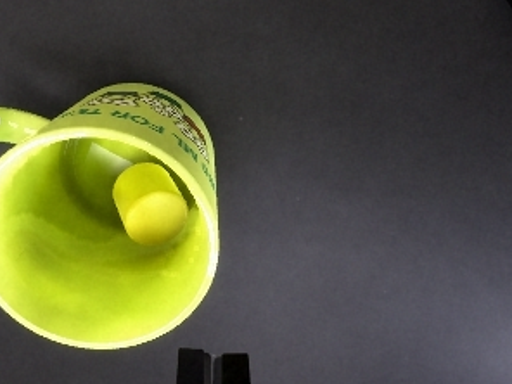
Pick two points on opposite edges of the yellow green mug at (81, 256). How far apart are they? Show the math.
Real span ≈ 8.7 cm
Edge pixels: (59, 116), (96, 349)
Span in pixels = √((96 − 59)² + (349 − 116)²) = 236 px
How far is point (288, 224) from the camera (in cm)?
26.8
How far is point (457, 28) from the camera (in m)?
0.237
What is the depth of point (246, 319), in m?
0.286
